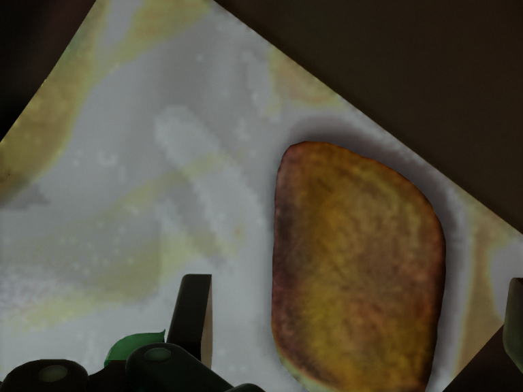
[request] How far apart sideways are the gripper tips and point (213,40), and in what direction? Use centimetres.
[reply] left: 4.0 cm
[request] Please check if the fingers are aligned to point (16,141) within 5 cm.
[reply] nope
[request] In gripper terms, how much left/right and up/down until the tool tip points at point (287,37)? Use centimetres.
[reply] left: 1.6 cm; up: 6.9 cm
[request] Point (213,40): how far in front of the fingers, along the direction the hand points? Use centimetres.
[reply] 4.5 cm
[request] Give the along-axis distance from the fingertip plane to point (287,37). Use centimetres.
[reply] 4.7 cm
[request] How far forward is point (16,141), measured from the fingertips along where the gripper points? Use centimetres.
[reply] 4.3 cm
